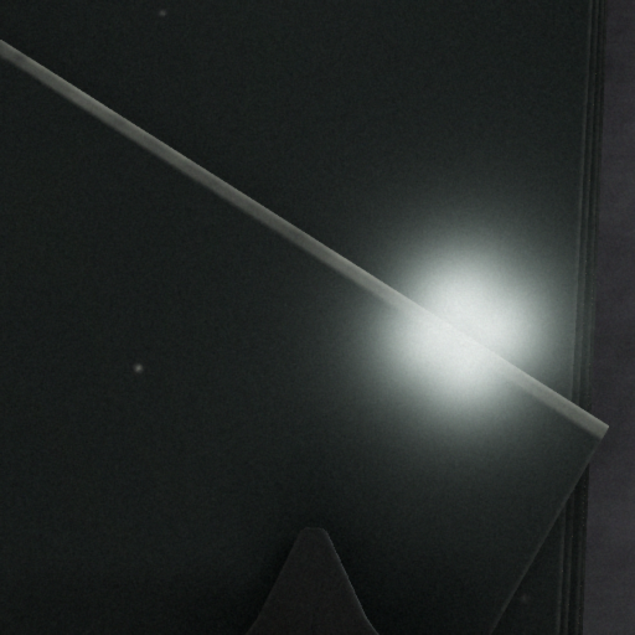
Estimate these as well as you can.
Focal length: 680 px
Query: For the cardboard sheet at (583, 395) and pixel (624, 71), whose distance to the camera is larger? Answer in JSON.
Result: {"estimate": "pixel (624, 71)"}
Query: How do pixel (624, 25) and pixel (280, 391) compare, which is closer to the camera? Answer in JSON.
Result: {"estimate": "pixel (280, 391)"}
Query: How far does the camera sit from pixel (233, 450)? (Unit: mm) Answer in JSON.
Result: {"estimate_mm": 144}
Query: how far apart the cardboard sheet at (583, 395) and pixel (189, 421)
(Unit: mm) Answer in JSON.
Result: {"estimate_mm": 87}
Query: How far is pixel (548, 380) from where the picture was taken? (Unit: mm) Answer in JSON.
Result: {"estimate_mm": 149}
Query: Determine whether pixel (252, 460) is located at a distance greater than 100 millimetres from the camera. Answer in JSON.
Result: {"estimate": true}
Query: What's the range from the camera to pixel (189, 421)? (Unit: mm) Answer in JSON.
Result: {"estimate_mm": 145}
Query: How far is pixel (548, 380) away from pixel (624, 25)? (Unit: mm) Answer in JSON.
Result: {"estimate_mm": 205}
